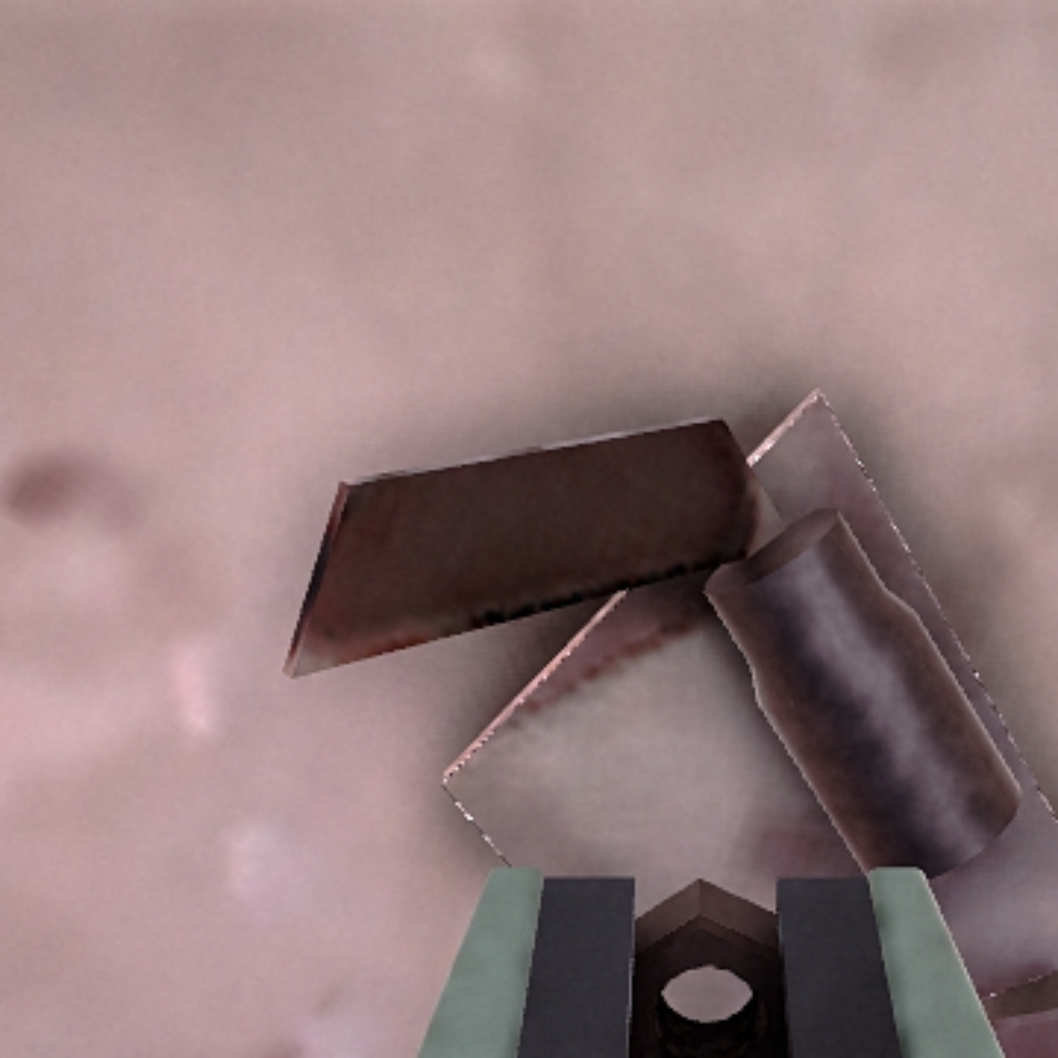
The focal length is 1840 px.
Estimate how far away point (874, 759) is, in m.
0.195
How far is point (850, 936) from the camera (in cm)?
14.3
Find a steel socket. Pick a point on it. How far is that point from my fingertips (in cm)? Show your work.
Where the fingertips would meet: pixel (706, 1004), depth ≈ 15.3 cm
Steel socket: pixel (827, 683), depth ≈ 19.3 cm
Ahead = object depth − fingertip depth = 19.3 − 15.3 = 4.0 cm
Right of the fingertips ≈ 1.3 cm
Down from the fingertips ≈ -2.3 cm
Straight-line distance = √(ahead² + right² + down²) = √(4.0² + 1.3² + (-2.3)²) = 4.8 cm
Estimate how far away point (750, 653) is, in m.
0.198
